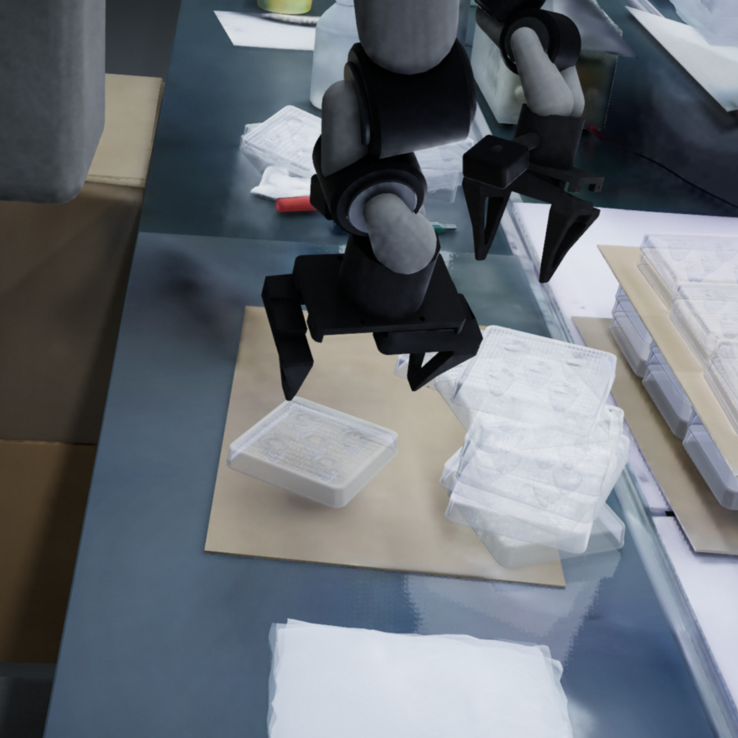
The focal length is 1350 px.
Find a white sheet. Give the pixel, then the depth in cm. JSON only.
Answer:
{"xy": [735, 70], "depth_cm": 218.9}

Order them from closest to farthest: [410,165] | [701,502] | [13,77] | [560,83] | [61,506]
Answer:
[410,165] → [13,77] → [701,502] → [560,83] → [61,506]

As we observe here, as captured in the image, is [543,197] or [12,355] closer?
[543,197]

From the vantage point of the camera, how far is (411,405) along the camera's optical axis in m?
1.142

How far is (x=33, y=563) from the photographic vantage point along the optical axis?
71.06 inches

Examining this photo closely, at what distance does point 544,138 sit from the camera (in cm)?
115.9

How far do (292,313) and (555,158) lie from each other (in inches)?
15.41

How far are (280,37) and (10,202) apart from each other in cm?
69.3

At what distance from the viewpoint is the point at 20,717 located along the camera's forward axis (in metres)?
1.533

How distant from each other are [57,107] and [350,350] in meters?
0.373

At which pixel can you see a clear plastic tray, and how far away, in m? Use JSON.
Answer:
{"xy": [464, 515], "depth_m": 0.959}

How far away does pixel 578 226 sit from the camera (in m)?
1.199

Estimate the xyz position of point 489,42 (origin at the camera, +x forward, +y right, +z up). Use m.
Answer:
(1.910, 0.171, 0.463)

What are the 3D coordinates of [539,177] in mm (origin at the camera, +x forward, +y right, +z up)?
(1161, 147, 165)

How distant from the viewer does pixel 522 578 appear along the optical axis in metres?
0.948

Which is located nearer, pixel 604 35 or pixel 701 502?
pixel 701 502

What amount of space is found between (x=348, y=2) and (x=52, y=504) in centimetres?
76.2

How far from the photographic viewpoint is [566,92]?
3.782ft

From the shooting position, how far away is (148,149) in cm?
164.2
